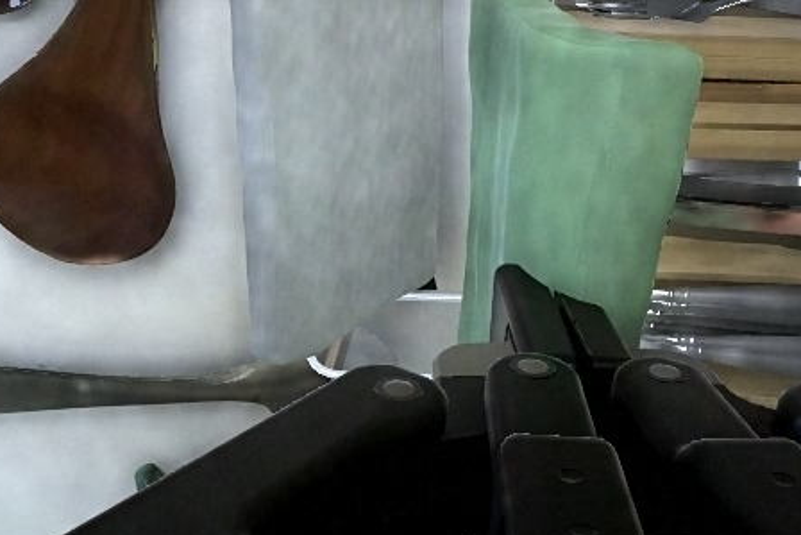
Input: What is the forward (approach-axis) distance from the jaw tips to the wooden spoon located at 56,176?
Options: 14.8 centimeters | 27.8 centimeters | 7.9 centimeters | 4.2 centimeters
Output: 14.8 centimeters
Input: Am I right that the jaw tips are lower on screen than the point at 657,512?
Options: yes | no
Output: no
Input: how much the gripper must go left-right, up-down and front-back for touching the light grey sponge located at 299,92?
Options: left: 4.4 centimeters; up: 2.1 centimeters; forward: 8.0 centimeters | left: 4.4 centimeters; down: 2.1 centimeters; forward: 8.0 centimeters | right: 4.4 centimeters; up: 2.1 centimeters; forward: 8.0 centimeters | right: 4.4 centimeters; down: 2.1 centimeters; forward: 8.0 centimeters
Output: left: 4.4 centimeters; up: 2.1 centimeters; forward: 8.0 centimeters
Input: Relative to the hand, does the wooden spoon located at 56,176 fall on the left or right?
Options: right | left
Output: left
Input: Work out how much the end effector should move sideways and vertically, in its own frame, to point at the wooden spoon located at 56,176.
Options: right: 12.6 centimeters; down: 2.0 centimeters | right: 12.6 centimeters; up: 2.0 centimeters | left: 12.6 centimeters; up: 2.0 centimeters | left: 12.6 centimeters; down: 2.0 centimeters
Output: left: 12.6 centimeters; down: 2.0 centimeters
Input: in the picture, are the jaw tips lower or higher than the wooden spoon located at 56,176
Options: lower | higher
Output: lower
